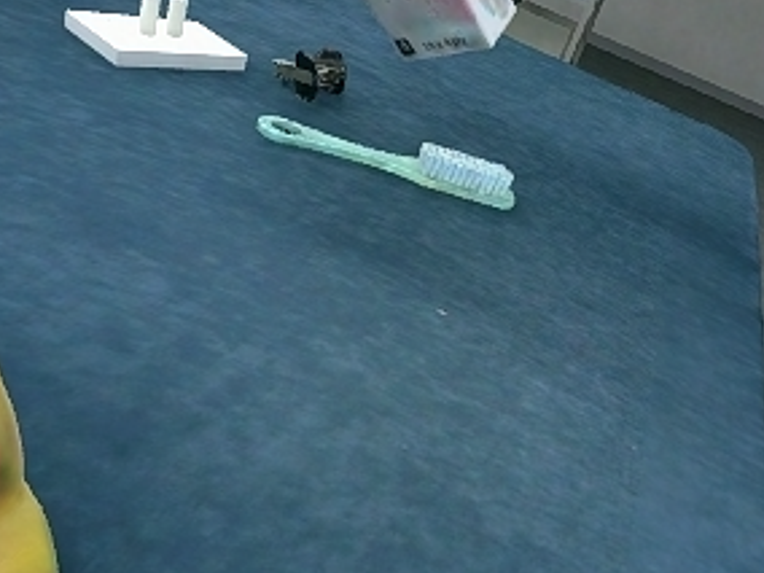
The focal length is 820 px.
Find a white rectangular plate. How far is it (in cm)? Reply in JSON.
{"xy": [108, 33], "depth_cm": 50.3}
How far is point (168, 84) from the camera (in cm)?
49.7
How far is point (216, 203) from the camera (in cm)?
39.6
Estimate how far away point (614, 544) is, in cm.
29.1
